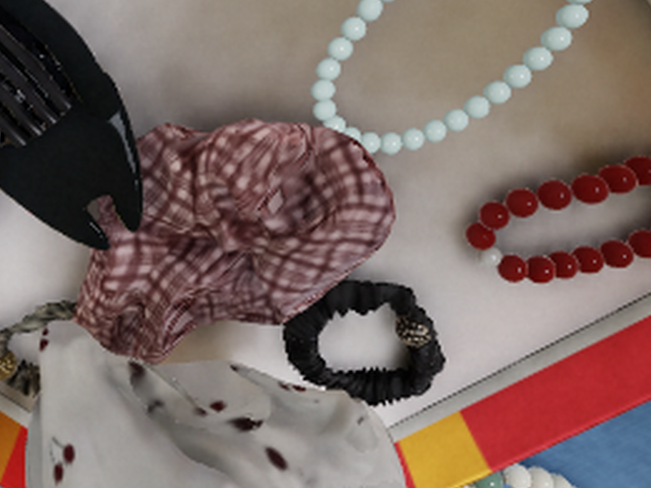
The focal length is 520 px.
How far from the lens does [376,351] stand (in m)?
0.227

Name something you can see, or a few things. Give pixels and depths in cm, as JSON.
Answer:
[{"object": "red bead bracelet", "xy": [609, 176], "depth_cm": 18.5}]

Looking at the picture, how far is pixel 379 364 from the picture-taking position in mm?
231

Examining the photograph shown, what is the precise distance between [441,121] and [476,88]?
0.042ft

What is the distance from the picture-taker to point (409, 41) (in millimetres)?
157

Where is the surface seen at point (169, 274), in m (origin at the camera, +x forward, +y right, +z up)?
(0.146, -0.047, -0.009)

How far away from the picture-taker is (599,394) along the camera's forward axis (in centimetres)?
22.2

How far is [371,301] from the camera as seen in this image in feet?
0.661

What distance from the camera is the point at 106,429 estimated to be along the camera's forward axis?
8.9cm

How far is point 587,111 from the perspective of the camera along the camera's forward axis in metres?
0.185

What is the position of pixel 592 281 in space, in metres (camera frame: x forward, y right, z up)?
(0.225, 0.081, -0.009)

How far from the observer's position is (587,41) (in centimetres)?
17.1
